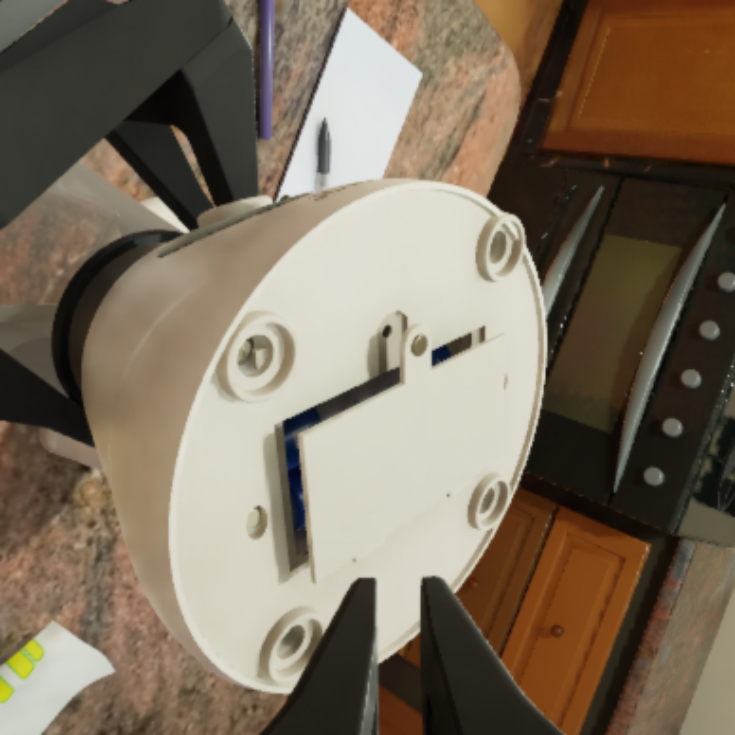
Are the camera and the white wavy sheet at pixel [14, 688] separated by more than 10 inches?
Yes.
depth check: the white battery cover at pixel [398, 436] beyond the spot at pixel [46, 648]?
No.
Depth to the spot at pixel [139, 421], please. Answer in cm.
Roughly 11.9 centimeters.
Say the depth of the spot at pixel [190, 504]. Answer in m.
Roughly 0.118 meters.
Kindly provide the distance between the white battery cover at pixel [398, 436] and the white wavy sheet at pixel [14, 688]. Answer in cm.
Roughly 46.5 centimeters.
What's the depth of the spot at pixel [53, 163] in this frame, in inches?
Roughly 5.6 inches.
